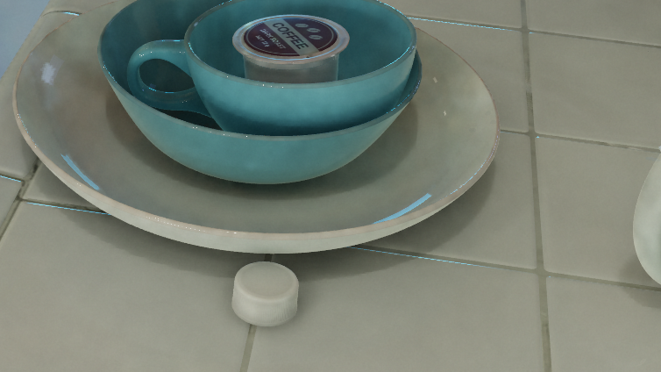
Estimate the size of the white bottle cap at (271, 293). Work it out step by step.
Actual size ≈ 2.5 cm
Edge pixels: (233, 291), (298, 296)
Apparent size = sqrt((298 - 233)^2 + (296 - 291)^2) = 65 px
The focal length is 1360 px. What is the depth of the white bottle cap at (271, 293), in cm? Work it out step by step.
Distance from the camera = focal length * actual size / apparent size = 1360 * 2.5 / 65 = 52.3 cm
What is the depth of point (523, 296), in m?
0.550
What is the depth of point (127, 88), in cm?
61.6
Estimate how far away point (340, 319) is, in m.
0.531
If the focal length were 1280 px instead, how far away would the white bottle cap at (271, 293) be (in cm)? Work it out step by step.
Distance from the camera = focal length * actual size / apparent size = 1280 * 2.5 / 65 = 49.2 cm
